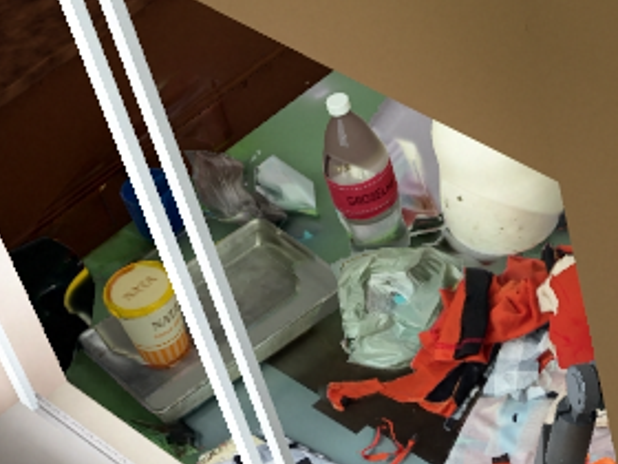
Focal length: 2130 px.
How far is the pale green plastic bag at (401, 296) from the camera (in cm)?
305.6
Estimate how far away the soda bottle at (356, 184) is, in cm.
290.5
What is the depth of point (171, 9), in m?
3.125
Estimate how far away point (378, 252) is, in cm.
292.0
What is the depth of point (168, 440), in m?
2.877
